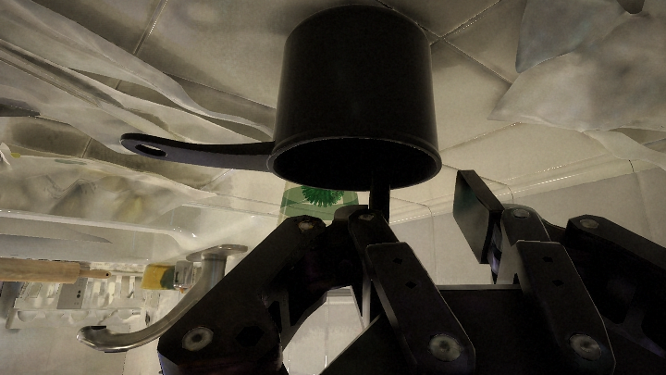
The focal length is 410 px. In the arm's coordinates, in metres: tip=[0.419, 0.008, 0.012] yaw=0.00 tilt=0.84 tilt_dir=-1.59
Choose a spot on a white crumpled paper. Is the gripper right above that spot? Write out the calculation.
White crumpled paper: pixel (636, 61)
Spot straight below the gripper: (413, 47)
Error right in the picture ~ 0.107 m
Error up in the picture ~ -0.001 m
Picture right, in the arm's axes = (cos(yaw), sin(yaw)) = (cos(0.00), sin(0.00)) = (1.000, 0.000)
Picture up, in the arm's axes = (-sin(yaw), cos(yaw)) = (0.000, 1.000)
Move = error right * picture right + error up * picture up = 0.107 * (1.000, 0.000) + (-0.001) * (0.000, 1.000) = (0.107, -0.001) m
New position = tip + move = (0.419, 0.008) + (0.107, -0.001) = (0.526, 0.007) m
Distance to move = sqrt(0.107**2 + (-0.001)**2) = 0.107 m
Lined up (within 0.02 m)? 0.107 >= 0.02, so no
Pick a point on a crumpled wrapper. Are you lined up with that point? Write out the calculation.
Crumpled wrapper: pixel (116, 183)
Spot straight below the gripper: (413, 47)
Error right in the picture ~ -0.253 m
Error up in the picture ~ -0.212 m
Picture right, in the arm's axes = (cos(yaw), sin(yaw)) = (cos(0.00), sin(0.00)) = (1.000, 0.000)
Picture up, in the arm's axes = (-sin(yaw), cos(yaw)) = (0.000, 1.000)
Move = error right * picture right + error up * picture up = -0.253 * (1.000, 0.000) + (-0.212) * (0.000, 1.000) = (-0.253, -0.212) m
New position = tip + move = (0.419, 0.008) + (-0.253, -0.212) = (0.166, -0.204) m
Distance to move = sqrt((-0.253)**2 + (-0.212)**2) = 0.330 m
Lined up (within 0.02 m)? 0.330 >= 0.02, so no
